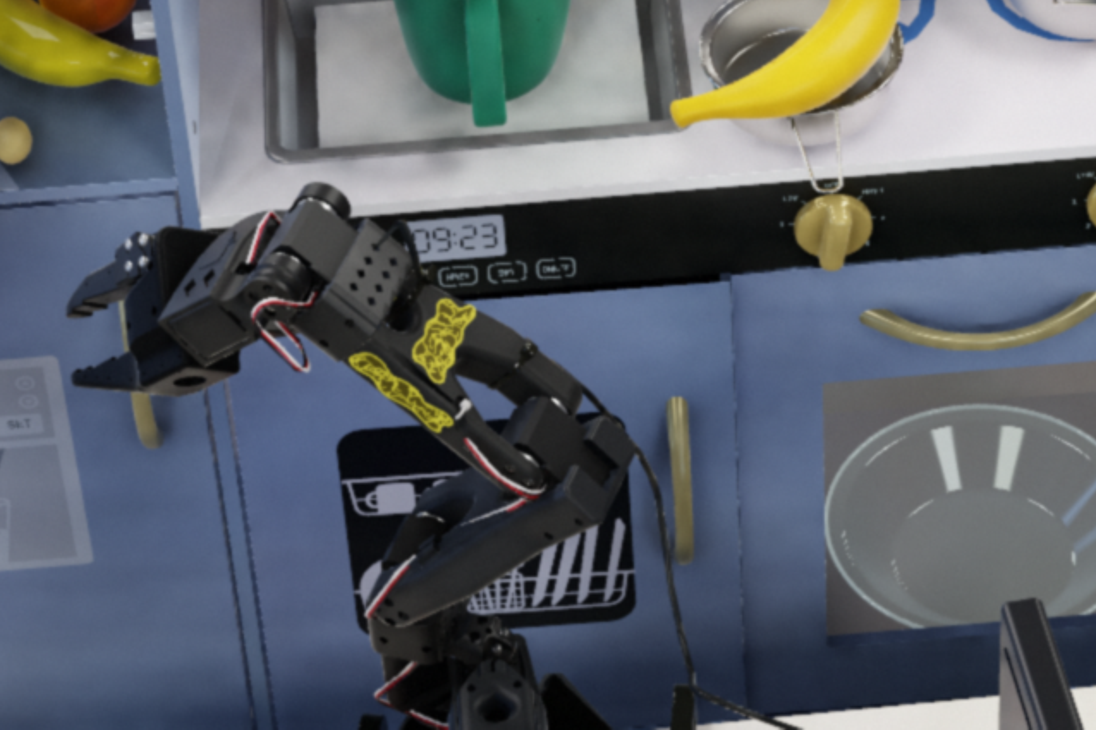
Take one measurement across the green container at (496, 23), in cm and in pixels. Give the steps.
Actual span ≈ 8.3 cm
Edge pixels: (403, 37), (568, 14)
Apparent span = sqrt((568 - 403)^2 + (37 - 14)^2) = 167 px
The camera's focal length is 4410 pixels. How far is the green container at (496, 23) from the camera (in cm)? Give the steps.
Depth = focal length * actual span / apparent span = 4410 * 8.3 / 167 = 219.2 cm
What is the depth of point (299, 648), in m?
2.36
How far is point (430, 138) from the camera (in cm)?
219.5
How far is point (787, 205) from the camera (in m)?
2.17
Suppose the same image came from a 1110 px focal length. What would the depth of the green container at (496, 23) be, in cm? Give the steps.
Depth = focal length * actual span / apparent span = 1110 * 8.3 / 167 = 55.2 cm
